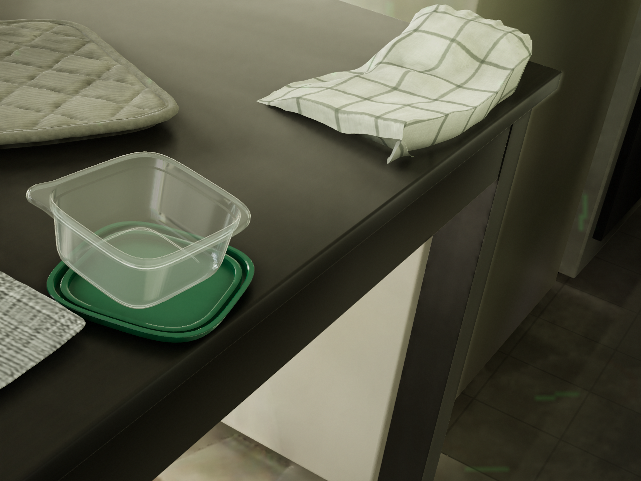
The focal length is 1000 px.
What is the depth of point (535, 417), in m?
1.651
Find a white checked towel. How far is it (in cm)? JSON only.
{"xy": [445, 43], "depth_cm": 79.9}
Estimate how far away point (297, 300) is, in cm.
61.1
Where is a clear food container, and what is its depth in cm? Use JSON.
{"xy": [169, 241], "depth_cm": 54.9}
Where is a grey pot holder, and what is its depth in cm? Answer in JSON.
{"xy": [81, 94], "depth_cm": 68.4}
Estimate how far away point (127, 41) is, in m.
0.818
